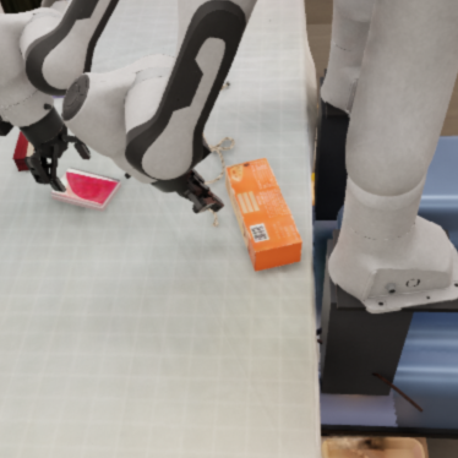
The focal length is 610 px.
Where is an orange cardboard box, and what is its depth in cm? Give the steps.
Pixel: (249, 189)
Edges: (237, 222), (287, 205)
Size in pixels = sqrt((287 - 237)**2 + (222 - 205)**2) = 53 px
Real size ~ 9.8 cm
Distance from the camera = focal length * real size / size in pixels = 610 * 9.8 / 53 = 112.8 cm
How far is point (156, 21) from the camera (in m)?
1.640
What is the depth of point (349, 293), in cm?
101.7
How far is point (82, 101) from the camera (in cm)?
79.4
